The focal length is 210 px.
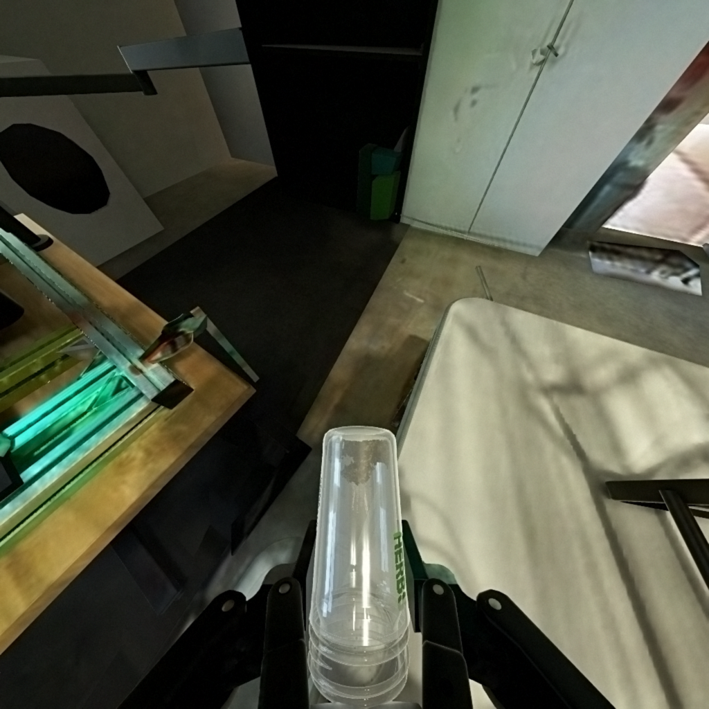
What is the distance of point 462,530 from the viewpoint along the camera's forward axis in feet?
0.556

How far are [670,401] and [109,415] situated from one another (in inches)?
26.07

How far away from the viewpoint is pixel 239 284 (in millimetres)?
1568

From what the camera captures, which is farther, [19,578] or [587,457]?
[19,578]

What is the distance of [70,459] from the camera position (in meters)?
0.253

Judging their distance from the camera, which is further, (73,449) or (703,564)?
(73,449)

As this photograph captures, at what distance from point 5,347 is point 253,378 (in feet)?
1.313

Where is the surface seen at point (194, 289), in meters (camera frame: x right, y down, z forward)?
(-1.151, -0.472, 1.541)

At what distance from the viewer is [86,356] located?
35.4cm

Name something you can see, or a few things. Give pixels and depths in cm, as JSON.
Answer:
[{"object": "black wire rack", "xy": [688, 496], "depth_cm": 13.6}]

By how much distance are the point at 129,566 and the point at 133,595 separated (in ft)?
0.422

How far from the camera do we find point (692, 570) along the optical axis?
0.521 feet

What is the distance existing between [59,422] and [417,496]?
0.452 meters

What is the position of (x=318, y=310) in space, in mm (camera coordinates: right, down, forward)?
(-245, -296, 1438)

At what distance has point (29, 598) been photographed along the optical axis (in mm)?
221

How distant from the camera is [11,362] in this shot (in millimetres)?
317

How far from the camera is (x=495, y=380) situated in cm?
24.0

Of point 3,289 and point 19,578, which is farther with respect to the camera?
point 3,289
